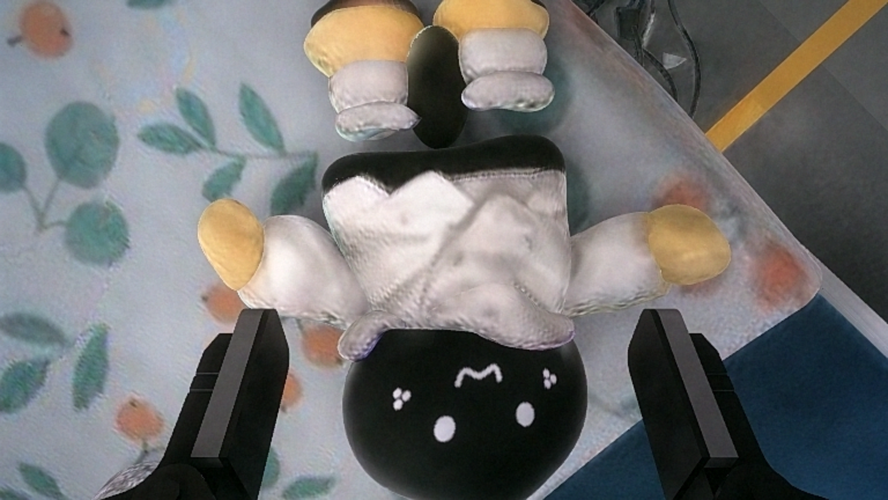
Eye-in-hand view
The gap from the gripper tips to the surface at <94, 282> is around 18.7 cm.
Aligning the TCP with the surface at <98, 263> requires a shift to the left.
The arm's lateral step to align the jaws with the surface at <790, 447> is 15.1 cm right.
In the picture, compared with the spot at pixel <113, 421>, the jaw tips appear higher.
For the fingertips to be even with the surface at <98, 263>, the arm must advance 7.9 cm.
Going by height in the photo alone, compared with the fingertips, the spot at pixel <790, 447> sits lower.
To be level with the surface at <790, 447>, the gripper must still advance 2.8 cm.
